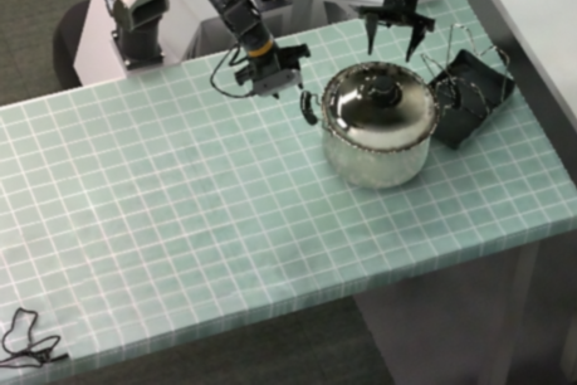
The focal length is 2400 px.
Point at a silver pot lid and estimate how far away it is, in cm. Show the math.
Pixel: (402, 116)
Endpoints: (323, 107), (436, 107)
Size in the image = 436 - 323 = 113 px
Physical size ≈ 21.3 cm
Depth = focal length * physical size / size in the image = 2400 * 21.3 / 113 = 452.4 cm
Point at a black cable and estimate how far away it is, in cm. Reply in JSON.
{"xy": [33, 354], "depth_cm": 425.3}
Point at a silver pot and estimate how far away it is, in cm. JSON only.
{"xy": [396, 164], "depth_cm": 452.3}
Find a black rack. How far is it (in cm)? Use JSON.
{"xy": [473, 76], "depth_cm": 478.5}
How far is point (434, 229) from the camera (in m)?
4.529
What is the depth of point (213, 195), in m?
4.529
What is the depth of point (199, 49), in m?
4.964
